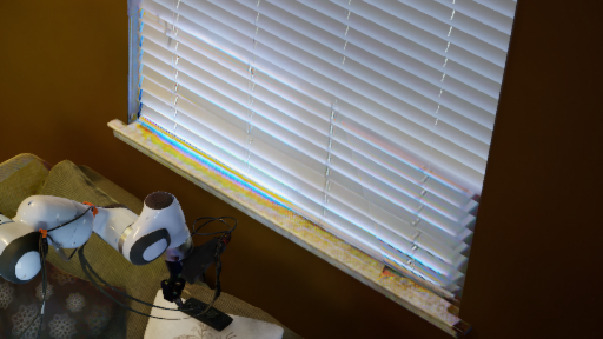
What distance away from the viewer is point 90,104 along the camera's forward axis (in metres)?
4.467

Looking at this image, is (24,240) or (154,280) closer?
(24,240)

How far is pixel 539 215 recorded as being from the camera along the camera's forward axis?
3426mm

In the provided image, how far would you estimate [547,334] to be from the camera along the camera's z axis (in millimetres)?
3569

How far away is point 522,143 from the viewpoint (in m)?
3.371

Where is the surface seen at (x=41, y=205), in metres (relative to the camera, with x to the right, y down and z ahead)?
(-0.566, 0.078, 3.152)

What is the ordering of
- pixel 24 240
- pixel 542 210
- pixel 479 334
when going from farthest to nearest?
1. pixel 479 334
2. pixel 542 210
3. pixel 24 240

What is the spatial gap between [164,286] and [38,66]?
4.202 ft

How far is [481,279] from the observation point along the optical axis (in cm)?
364.4

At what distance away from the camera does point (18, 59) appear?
4.632m

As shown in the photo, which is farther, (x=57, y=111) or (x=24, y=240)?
(x=57, y=111)

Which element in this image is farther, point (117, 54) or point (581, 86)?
point (117, 54)

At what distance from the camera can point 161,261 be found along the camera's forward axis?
394.3 cm

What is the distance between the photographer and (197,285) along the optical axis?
3907 millimetres

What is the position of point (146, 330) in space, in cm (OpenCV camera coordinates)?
(-41.0, 42.5, 382.8)

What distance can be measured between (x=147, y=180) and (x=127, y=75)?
348 millimetres

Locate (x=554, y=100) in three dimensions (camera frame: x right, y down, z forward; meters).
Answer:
(0.569, -0.155, 3.258)

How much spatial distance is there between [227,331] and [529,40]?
108.8 cm

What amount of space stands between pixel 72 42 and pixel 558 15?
1.769m

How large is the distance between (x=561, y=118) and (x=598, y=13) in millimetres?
287

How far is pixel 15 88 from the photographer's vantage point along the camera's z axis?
4.711 metres

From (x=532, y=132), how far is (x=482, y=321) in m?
0.605

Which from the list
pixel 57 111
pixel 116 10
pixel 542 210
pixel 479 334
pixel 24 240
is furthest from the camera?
pixel 57 111
